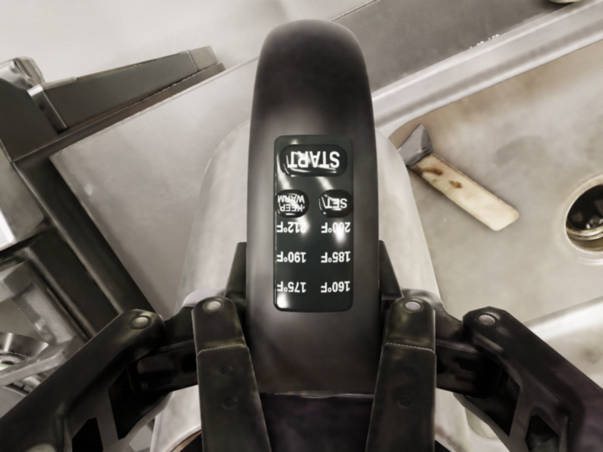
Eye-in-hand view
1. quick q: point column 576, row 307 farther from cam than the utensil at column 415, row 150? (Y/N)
Y.
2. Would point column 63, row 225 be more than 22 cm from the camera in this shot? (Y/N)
Y.
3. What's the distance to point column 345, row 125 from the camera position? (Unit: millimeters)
135 mm.
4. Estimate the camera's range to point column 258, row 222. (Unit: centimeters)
13.2 cm.
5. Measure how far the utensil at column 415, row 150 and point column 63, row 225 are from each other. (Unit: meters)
0.339 m.
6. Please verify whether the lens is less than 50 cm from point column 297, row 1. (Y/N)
N.
